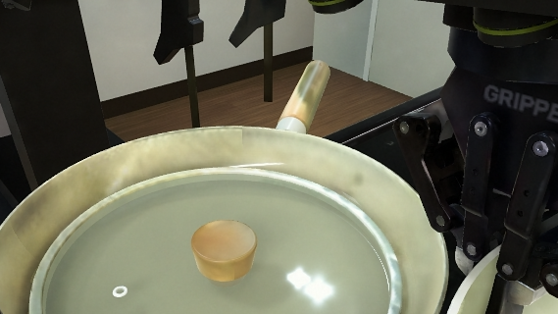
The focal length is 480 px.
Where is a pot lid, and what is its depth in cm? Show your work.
Position in the image: (162, 268)
Endpoints: (30, 295), (403, 295)
Size in pixels = 403 - 30 = 373 px
Real size ≈ 23.8 cm
Distance = focal length · real size / size in pixels = 480 · 23.8 / 373 = 30.6 cm
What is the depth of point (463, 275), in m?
0.375
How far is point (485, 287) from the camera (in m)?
0.208
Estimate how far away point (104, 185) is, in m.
0.392
